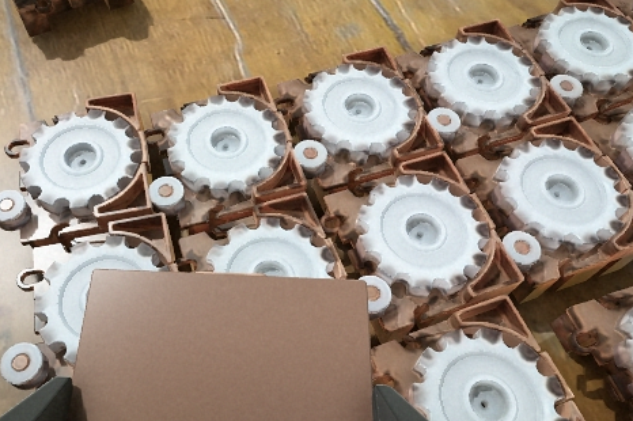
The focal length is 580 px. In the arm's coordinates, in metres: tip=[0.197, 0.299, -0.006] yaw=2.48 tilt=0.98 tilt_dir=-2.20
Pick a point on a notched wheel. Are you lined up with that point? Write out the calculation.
Notched wheel: at (84, 160)
Spot straight below the gripper: (221, 410)
Gap right in the picture ~ -0.064 m
Gap up in the picture ~ 0.105 m
Picture right, in the arm's axes = (cos(yaw), sin(yaw)) = (cos(2.48), sin(2.48)) = (-0.789, 0.614)
Picture up, in the arm's axes = (-sin(yaw), cos(yaw)) = (-0.614, -0.789)
Move = gap right * picture right + gap up * picture up = -0.064 * (-0.789, 0.614) + 0.105 * (-0.614, -0.789) = (-0.014, -0.122) m
Target = tip + move = (0.197, 0.299) + (-0.014, -0.122) = (0.183, 0.177) m
Length of the move = sqrt((-0.014)**2 + (-0.122)**2) = 0.123 m
Lined up (within 0.02 m)? 0.123 >= 0.02, so no
